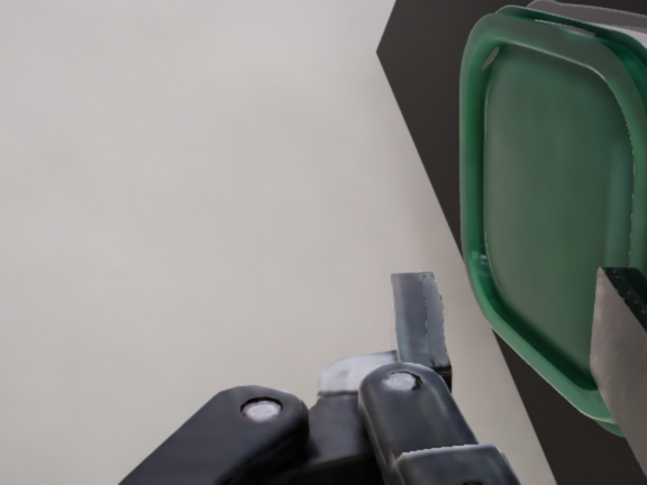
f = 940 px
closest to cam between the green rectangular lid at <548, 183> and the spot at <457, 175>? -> green rectangular lid at <548, 183>
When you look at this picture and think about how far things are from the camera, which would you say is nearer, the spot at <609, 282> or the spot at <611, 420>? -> spot at <609, 282>
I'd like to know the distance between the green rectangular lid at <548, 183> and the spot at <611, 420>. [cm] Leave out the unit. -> 5.4
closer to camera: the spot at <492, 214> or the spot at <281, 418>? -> spot at <281, 418>
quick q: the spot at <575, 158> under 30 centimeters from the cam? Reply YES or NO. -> YES
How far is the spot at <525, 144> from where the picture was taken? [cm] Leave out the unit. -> 21.9
